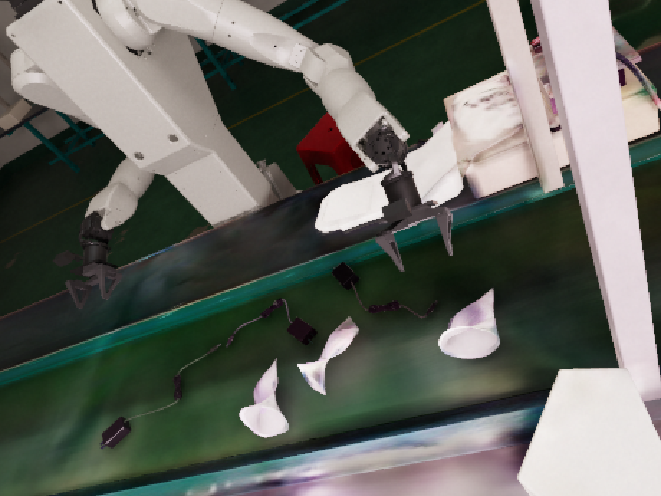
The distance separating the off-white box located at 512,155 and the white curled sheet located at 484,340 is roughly 15.2 inches.
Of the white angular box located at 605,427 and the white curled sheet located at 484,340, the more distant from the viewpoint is the white curled sheet.
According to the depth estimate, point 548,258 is 35.2 inches from the camera.
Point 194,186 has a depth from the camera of 58.7 inches.
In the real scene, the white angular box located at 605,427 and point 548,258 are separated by 15.1 inches, point to point.
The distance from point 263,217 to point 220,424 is 24.5 inches.
